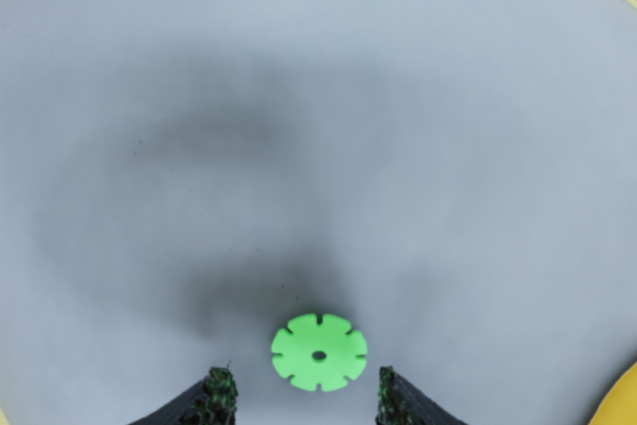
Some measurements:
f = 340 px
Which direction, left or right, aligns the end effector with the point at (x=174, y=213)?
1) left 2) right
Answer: 1) left
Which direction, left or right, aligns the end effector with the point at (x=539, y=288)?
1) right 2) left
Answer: 1) right
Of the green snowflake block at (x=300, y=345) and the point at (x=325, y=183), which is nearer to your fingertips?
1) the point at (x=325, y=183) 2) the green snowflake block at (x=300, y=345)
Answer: 2) the green snowflake block at (x=300, y=345)
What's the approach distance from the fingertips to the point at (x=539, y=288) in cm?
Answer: 1.7 centimetres
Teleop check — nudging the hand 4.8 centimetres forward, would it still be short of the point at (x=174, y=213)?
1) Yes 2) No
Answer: 2) No
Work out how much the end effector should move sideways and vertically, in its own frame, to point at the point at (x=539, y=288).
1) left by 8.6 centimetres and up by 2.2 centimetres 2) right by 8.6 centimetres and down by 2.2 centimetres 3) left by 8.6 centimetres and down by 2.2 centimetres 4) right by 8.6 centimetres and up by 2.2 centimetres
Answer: 4) right by 8.6 centimetres and up by 2.2 centimetres
